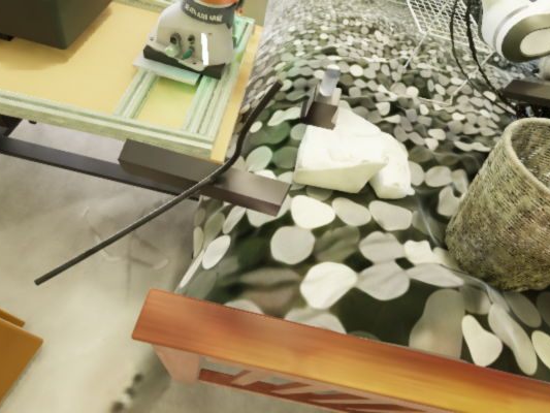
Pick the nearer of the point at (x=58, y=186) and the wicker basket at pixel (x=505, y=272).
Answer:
the wicker basket at pixel (x=505, y=272)
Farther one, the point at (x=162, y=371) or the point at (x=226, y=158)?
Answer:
the point at (x=162, y=371)
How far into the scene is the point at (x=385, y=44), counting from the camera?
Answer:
113.8 centimeters
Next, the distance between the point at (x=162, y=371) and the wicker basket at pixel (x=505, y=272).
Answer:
109.7 centimeters
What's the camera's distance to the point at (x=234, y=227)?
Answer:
71.0 centimeters
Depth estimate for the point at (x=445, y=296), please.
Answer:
56.1 centimeters
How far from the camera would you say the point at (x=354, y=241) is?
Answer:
65.9 centimeters
